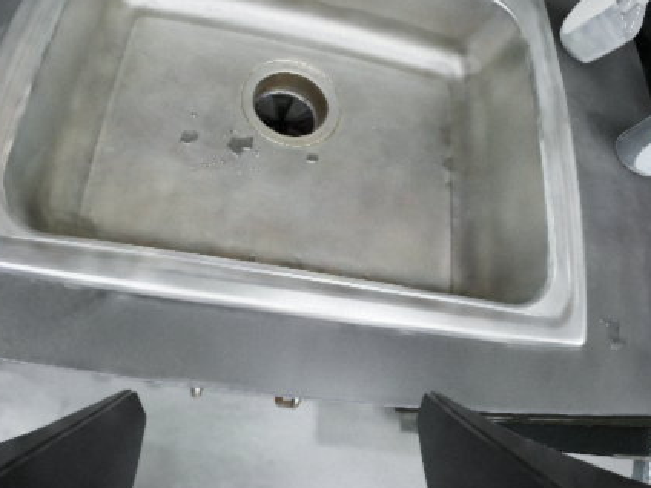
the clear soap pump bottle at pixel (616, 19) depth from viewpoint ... 459 millimeters
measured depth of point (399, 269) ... 536 millimeters
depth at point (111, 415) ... 88 millimeters
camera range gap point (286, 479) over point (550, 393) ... 718 millimeters
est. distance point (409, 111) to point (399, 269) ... 203 millimeters
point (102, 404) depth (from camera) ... 89 millimeters
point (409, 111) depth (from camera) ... 605 millimeters
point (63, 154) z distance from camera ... 452 millimeters
